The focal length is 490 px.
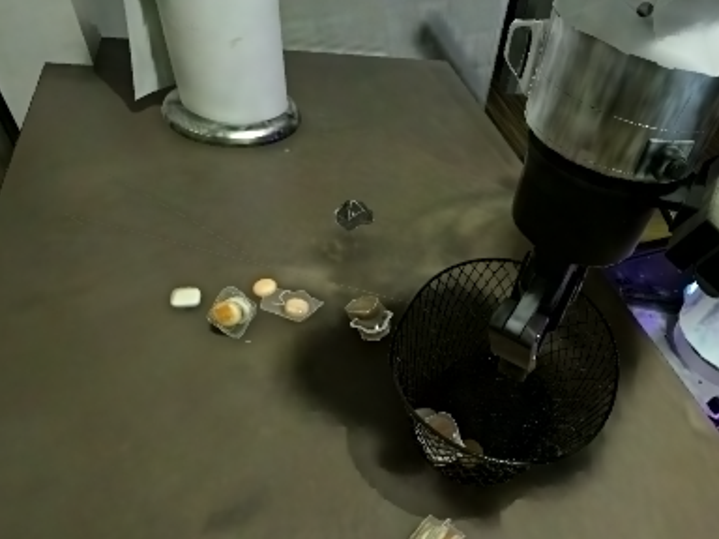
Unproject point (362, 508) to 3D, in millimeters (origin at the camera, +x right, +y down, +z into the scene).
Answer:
(6, 184, 370)

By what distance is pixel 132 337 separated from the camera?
0.494 meters

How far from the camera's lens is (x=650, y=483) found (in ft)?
1.215

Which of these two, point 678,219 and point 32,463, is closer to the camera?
point 678,219

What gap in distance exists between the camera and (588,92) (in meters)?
0.186

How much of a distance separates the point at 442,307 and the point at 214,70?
0.410 m

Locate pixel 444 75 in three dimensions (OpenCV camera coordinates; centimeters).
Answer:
(18.0, -37.1, 98.2)

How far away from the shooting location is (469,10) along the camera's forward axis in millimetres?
1536

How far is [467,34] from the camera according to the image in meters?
1.582

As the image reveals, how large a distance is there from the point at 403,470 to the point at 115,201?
17.55 inches

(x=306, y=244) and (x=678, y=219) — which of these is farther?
(x=306, y=244)

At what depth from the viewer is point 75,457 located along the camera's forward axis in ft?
1.347

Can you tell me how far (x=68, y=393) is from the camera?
0.451 metres

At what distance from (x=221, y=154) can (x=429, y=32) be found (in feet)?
3.599

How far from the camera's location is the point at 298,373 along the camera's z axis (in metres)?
0.464

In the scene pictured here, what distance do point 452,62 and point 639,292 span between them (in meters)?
1.218

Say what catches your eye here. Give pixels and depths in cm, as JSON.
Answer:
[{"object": "silver paper towel holder", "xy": [208, 128], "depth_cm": 73.0}, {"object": "clear plastic package", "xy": [306, 305], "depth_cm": 50.9}, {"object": "black wire mesh bowl", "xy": [513, 463], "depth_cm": 28.5}]

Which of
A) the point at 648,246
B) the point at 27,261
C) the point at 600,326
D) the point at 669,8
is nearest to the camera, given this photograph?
the point at 669,8
